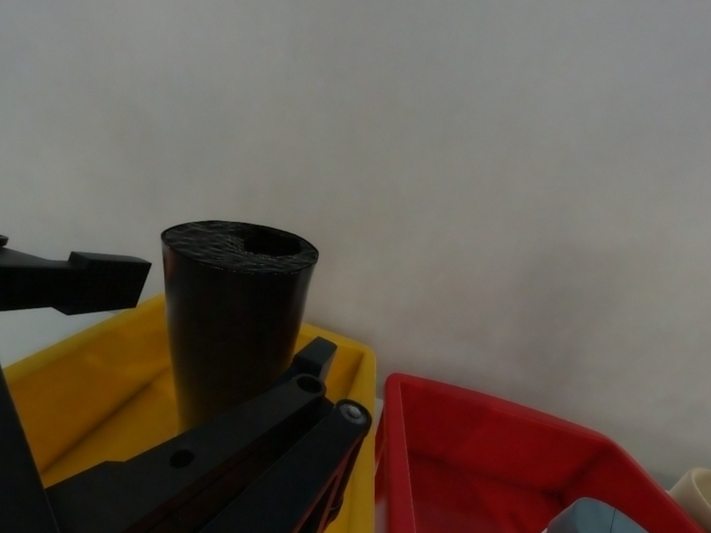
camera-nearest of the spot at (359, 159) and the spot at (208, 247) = spot at (208, 247)
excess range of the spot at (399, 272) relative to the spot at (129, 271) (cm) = 10.6
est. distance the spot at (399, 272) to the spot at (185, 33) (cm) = 22.3
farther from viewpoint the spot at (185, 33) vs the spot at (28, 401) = spot at (185, 33)
